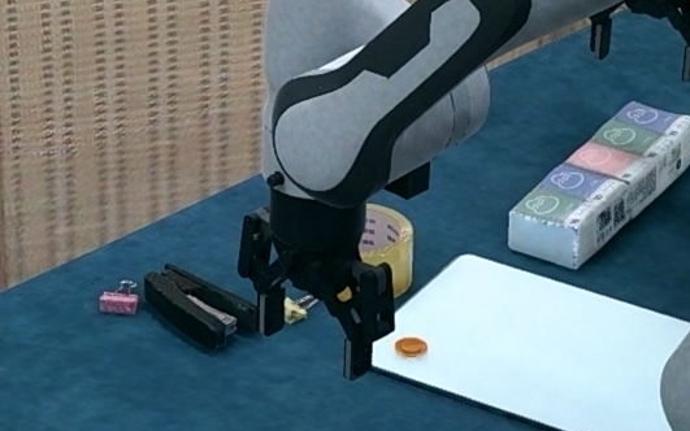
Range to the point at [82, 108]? 3.26 m
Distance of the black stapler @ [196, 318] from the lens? 2.55 m
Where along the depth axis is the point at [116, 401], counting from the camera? 2.47 m
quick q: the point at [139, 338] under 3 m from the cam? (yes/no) Yes
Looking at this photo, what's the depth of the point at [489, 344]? 2.56 m
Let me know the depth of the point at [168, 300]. 2.57 m
